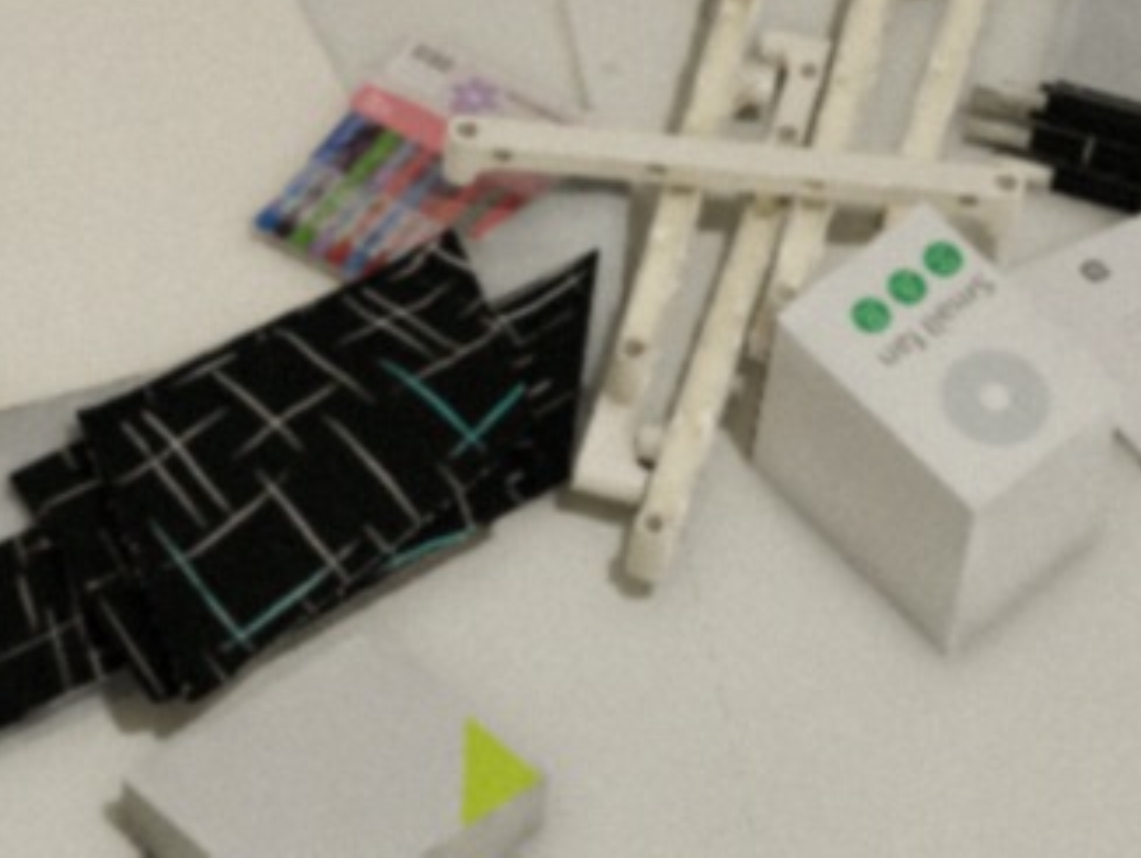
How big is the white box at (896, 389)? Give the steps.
Physical size ~ 17.2 cm
Endpoints: (802, 297), (1066, 556)
Size in the image = sqrt((1066 - 802)**2 + (556 - 297)**2) = 370 px
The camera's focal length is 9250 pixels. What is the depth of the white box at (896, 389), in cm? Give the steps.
Depth = focal length * physical size / size in the image = 9250 * 17.2 / 370 = 430.0 cm
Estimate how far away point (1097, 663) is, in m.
4.135
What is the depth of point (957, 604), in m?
4.102
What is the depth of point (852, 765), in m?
4.088
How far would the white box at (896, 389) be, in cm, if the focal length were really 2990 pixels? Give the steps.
Depth = focal length * physical size / size in the image = 2990 * 17.2 / 370 = 139.0 cm
